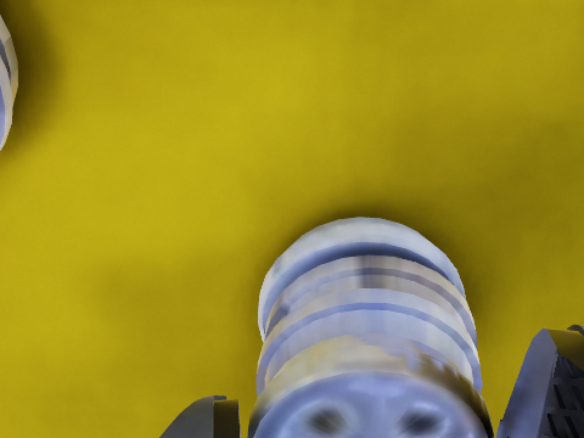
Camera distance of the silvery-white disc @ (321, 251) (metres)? Maybe 0.095 m.
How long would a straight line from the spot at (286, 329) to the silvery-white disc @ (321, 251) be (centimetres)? Roughly 1.1 cm.
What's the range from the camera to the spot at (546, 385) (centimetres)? About 6.0 cm from the camera.
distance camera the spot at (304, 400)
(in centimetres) Estimated at 8.1 cm.
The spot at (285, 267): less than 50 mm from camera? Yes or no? No.
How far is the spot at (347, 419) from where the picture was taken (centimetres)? It's about 8.2 cm away.
